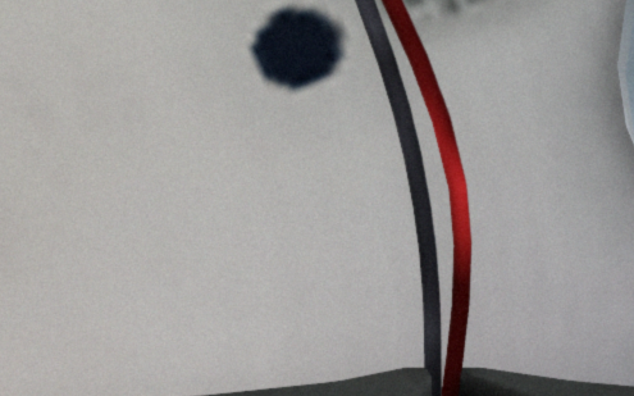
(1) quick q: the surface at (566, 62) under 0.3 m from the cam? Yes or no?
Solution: yes
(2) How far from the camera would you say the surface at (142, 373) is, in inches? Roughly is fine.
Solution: 8 in
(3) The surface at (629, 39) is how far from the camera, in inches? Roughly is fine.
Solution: 6 in
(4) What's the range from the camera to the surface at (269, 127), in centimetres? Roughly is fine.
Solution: 19 cm
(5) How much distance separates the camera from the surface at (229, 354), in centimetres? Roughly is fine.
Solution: 20 cm
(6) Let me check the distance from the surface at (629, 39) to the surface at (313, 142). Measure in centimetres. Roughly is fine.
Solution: 5 cm
